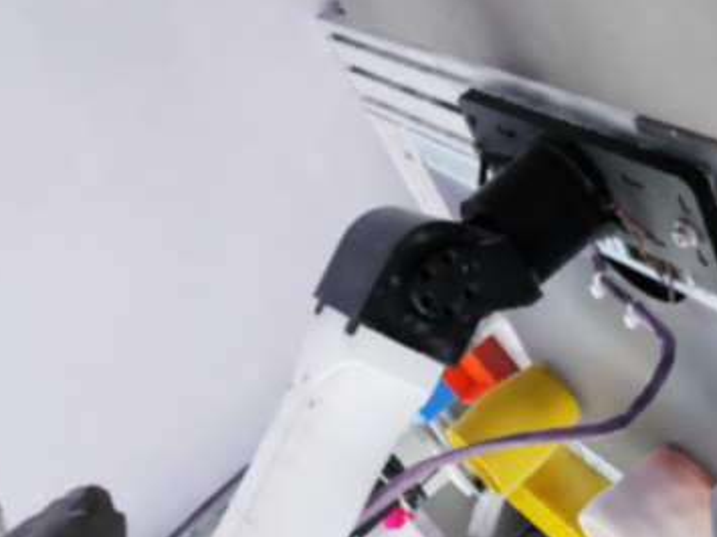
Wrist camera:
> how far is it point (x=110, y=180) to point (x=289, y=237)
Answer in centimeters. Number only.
16
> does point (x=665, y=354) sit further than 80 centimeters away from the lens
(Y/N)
N.
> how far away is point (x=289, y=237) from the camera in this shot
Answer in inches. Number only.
34
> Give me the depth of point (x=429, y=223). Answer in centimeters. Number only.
49
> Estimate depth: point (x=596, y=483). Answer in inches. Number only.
39
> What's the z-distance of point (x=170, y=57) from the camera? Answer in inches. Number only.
30
